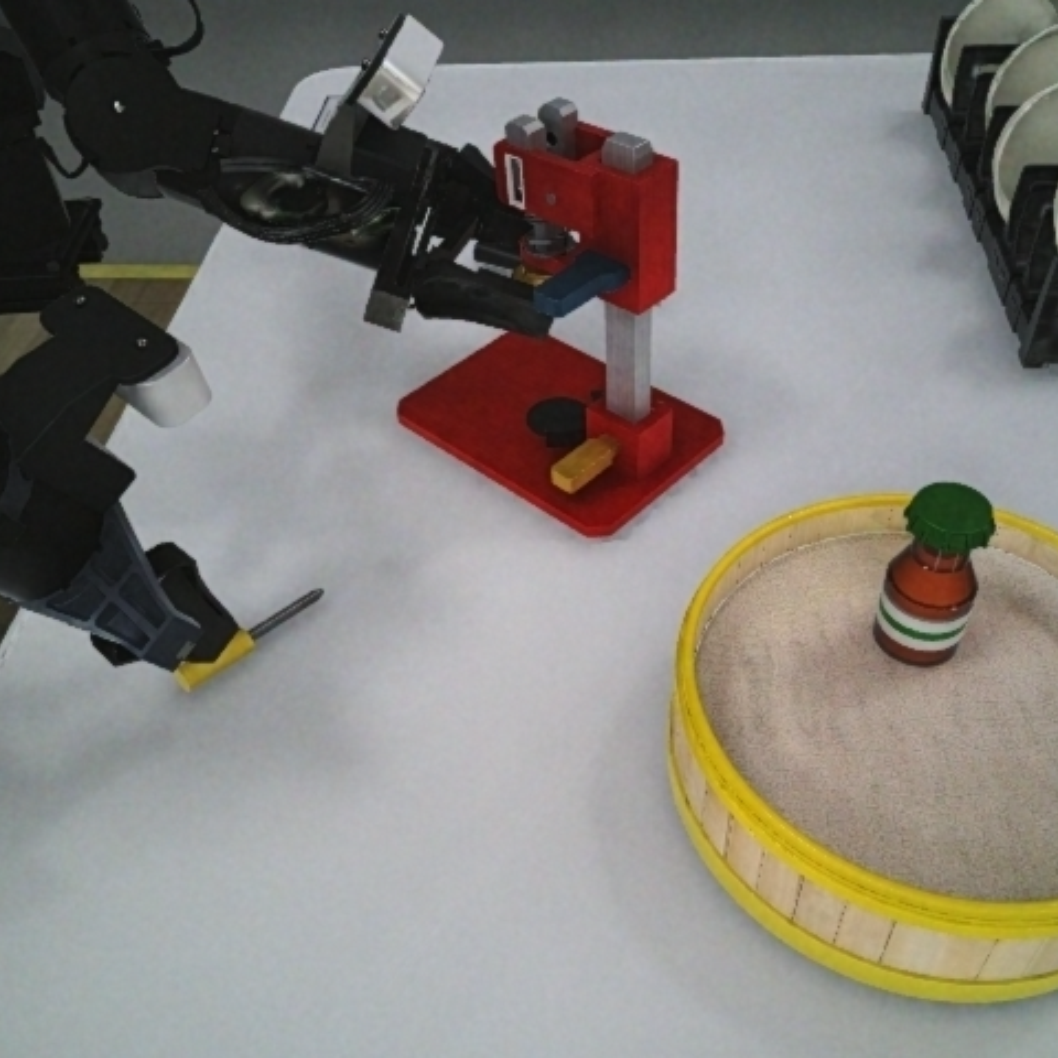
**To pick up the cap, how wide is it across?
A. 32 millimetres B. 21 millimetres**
A

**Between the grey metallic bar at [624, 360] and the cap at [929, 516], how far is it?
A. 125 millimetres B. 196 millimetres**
B

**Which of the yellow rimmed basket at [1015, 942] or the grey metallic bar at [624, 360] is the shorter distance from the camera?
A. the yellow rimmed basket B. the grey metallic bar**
A

